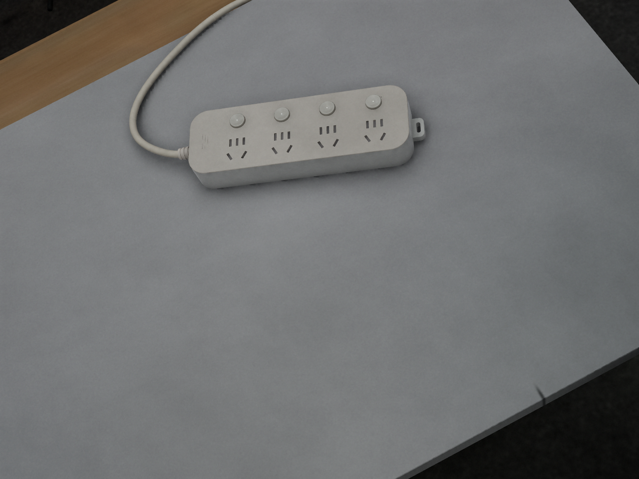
The depth at the white power cord at (x=144, y=93) is 38.0 inches.
The distance from the camera to the white power strip at (x=321, y=139) comes out to 33.9 inches.
Checking the spot at pixel (x=186, y=471) against the spot at pixel (x=157, y=200), the farther from the camera turns out to be the spot at pixel (x=157, y=200).
The image puts the spot at pixel (x=493, y=57) at a depth of 35.3 inches.
The estimated distance from the white power cord at (x=144, y=93) to the spot at pixel (x=561, y=75) is 15.9 inches.
The Euclidean distance from the white power strip at (x=321, y=139) to the spot at pixel (x=186, y=471) measures 12.1 inches.
Going straight from the spot at pixel (x=291, y=147) to the spot at pixel (x=493, y=57) covers 8.2 inches.
From where the picture was taken, the spot at pixel (x=475, y=281) is about 31.6 inches away.
